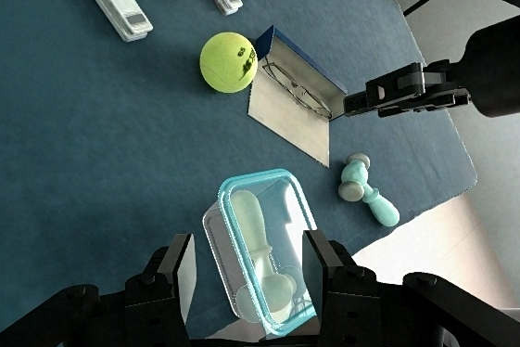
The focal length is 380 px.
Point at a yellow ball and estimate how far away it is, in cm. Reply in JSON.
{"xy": [234, 55], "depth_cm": 41.2}
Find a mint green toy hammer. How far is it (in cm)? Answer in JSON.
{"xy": [378, 204], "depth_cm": 57.9}
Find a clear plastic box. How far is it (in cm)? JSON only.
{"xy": [217, 241], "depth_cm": 36.3}
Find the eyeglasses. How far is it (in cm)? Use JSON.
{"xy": [290, 78], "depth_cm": 52.8}
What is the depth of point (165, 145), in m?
0.385
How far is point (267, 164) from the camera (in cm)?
47.8
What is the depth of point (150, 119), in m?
0.383
